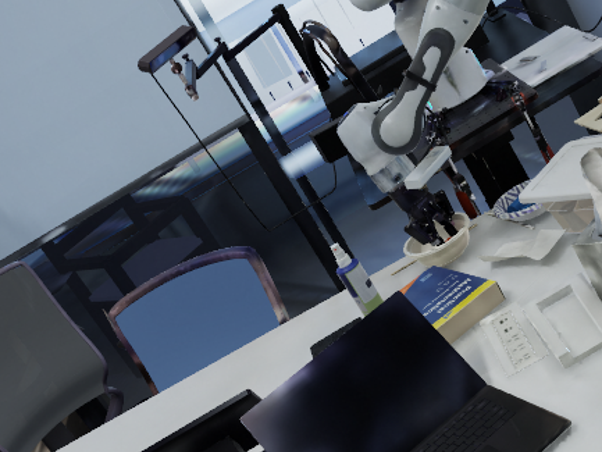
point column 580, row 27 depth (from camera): 3.9 m
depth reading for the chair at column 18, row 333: 3.3 m
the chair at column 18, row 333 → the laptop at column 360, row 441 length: 1.8 m
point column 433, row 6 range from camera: 2.1 m
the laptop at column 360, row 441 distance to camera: 1.8 m
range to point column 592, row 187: 1.7 m
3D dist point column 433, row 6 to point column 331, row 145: 0.8 m
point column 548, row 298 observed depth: 1.9 m
